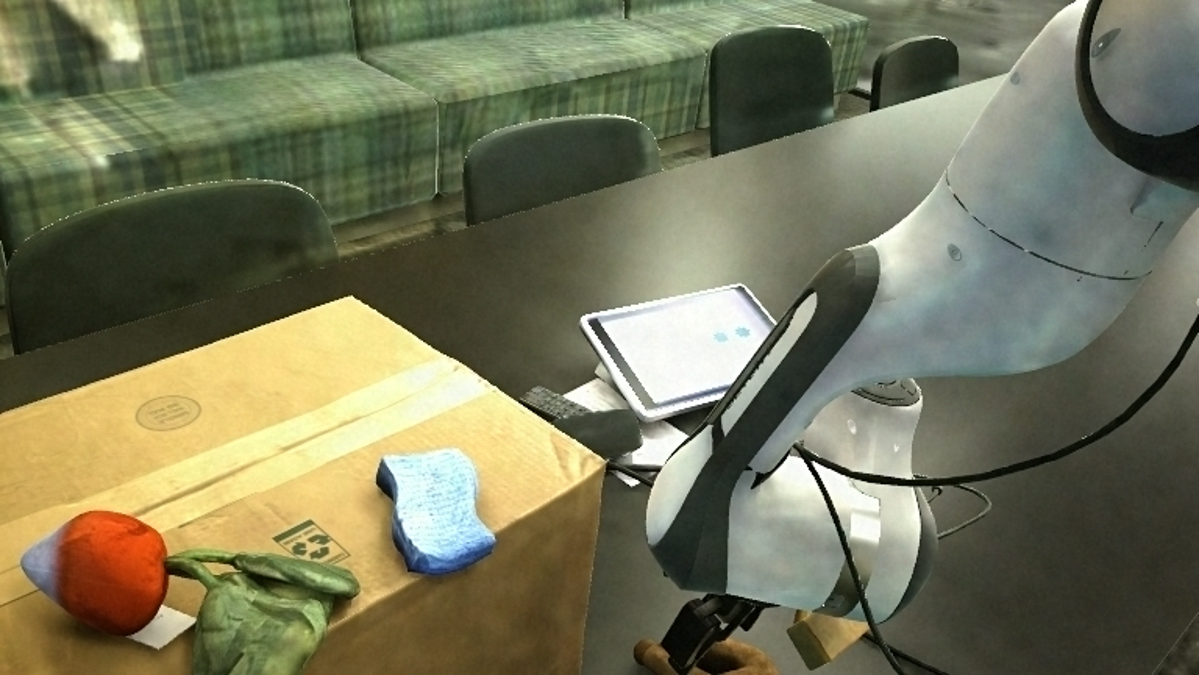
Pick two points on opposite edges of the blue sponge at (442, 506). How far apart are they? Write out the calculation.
True span ≈ 6.3 cm
Endpoints: (392, 521), (477, 497)
Apparent span = √((477 - 392)² + (521 - 497)²) = 88 px
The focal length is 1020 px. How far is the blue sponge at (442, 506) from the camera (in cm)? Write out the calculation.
Depth = focal length × true span / apparent span = 1020 × 6.3 / 88 = 73.0 cm
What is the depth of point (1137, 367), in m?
1.593
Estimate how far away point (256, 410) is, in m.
0.841
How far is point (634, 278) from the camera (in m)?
1.684
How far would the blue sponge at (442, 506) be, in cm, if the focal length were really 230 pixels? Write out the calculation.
Depth = focal length × true span / apparent span = 230 × 6.3 / 88 = 16.5 cm
